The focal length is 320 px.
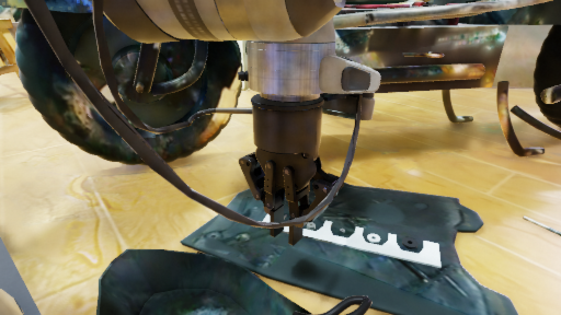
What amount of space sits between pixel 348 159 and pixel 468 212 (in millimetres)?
353

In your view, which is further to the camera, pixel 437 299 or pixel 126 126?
pixel 437 299

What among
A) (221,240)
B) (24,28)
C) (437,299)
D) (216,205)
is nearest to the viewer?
(216,205)

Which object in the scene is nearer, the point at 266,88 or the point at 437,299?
the point at 266,88

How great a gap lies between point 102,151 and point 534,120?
91.6 cm

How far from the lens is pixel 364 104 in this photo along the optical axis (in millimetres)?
364

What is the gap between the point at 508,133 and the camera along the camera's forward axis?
0.75 m

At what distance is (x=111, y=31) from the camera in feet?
1.99

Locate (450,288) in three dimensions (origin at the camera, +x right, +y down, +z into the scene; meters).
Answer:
(0.215, 0.165, 0.407)

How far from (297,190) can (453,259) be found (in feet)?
0.86

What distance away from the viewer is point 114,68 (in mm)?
609

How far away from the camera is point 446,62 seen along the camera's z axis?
63.7cm

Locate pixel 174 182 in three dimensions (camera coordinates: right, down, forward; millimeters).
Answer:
(-49, 11, 150)

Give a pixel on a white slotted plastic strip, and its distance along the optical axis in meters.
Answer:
(427,257), 0.451 meters

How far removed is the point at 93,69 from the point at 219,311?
0.52 m

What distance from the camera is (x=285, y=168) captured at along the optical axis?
13.84 inches

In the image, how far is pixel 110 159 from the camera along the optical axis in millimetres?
690

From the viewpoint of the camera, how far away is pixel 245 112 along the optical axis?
0.36 m
